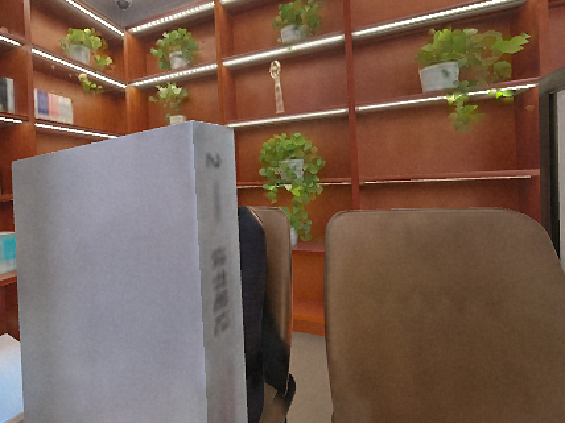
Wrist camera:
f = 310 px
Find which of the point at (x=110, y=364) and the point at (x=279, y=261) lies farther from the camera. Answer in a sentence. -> When the point at (x=110, y=364) and the point at (x=279, y=261) are compared by camera distance, the farther is the point at (x=279, y=261).
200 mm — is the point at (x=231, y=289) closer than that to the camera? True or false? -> True
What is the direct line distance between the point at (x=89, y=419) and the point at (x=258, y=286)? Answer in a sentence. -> As the crow flies, the point at (x=89, y=419) to the point at (x=258, y=286) is 626 mm.
